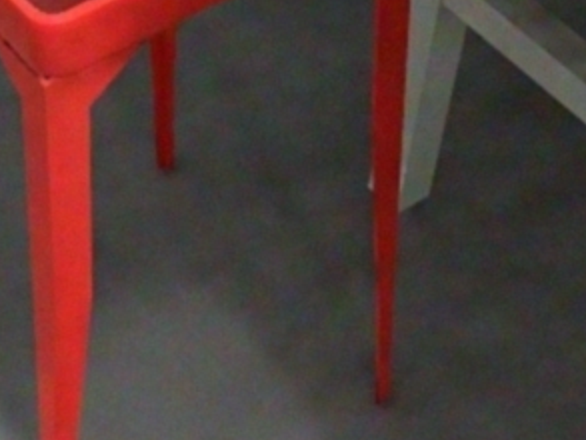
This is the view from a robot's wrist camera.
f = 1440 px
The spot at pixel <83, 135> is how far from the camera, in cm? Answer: Roughly 84.5 cm.
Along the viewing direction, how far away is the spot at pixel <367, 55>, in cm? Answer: Roughly 161.9 cm.
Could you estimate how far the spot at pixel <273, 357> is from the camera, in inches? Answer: Roughly 53.3 in.
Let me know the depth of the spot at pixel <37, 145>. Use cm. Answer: Roughly 84.3 cm.
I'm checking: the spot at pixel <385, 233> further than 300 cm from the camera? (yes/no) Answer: No.
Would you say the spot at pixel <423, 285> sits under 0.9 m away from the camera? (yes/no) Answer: No.
